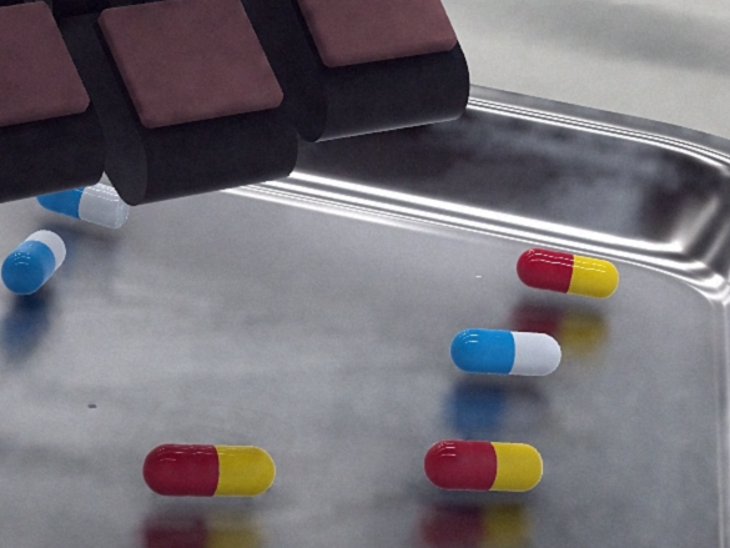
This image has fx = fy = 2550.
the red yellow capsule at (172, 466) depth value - 361 millimetres
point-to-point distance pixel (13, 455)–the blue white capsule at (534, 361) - 100 millimetres
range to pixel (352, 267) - 476 millimetres
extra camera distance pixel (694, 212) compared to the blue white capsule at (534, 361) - 76 millimetres
